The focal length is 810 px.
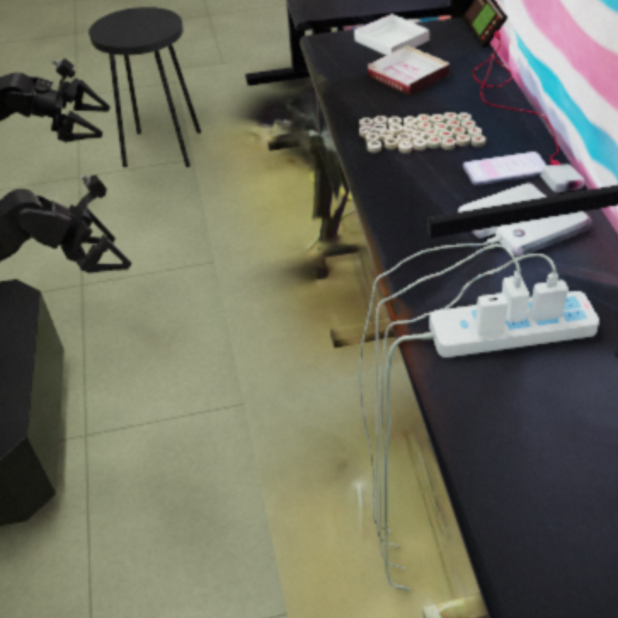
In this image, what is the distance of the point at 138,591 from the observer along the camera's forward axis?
1698 mm

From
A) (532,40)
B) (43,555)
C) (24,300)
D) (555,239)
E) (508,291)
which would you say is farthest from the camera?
(24,300)

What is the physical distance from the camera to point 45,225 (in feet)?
4.429

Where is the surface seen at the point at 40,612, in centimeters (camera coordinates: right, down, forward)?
(-56.6, 63.9, 167.9)

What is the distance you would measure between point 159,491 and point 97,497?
14.3cm

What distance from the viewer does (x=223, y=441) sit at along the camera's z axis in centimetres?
198.9

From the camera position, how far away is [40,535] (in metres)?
1.822

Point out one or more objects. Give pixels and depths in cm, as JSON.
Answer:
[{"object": "white power strip", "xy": [453, 337], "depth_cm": 112.0}, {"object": "white box lid", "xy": [380, 31], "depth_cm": 190.8}, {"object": "black phone", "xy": [489, 14], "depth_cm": 183.7}]

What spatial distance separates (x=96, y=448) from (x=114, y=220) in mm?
959

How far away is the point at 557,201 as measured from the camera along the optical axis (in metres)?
0.881

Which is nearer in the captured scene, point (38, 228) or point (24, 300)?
point (38, 228)

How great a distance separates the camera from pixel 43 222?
134.6 centimetres

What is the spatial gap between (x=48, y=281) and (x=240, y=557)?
3.832 feet

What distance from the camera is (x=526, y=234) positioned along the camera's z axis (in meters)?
1.287

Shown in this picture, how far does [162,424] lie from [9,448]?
434mm

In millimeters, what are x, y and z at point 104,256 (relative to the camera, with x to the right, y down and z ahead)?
(-635, -159, 2575)

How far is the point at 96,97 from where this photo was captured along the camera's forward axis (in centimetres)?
182.6
